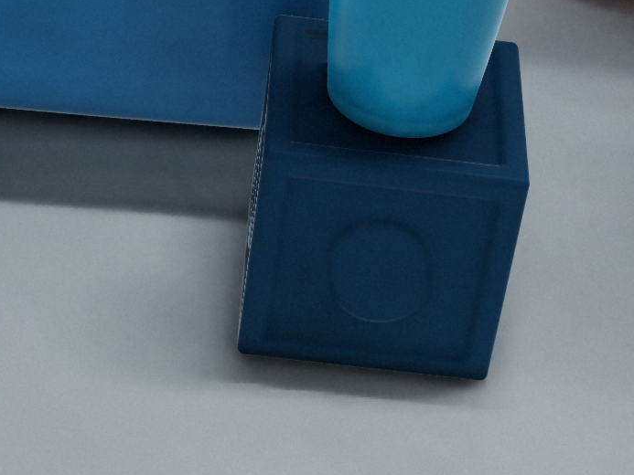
> Depth of the point at (252, 251) from the viewer?
[A] 74 centimeters [B] 47 centimeters
B
> I'd like the distance from the camera to the point at (319, 103).
[A] 75 centimeters [B] 47 centimeters
B
> So how far is the point at (274, 408) from the point at (195, 438)?
[A] 2 centimeters [B] 4 centimeters
A
> Depth reading at the point at (160, 357)?
[A] 30 centimeters [B] 126 centimeters [C] 48 centimeters [D] 78 centimeters
C
> Looking at this photo, what's the depth of the point at (274, 408)?
[A] 47 centimeters [B] 27 centimeters
A
> Say the depth of the point at (163, 306).
[A] 49 centimeters [B] 71 centimeters
A
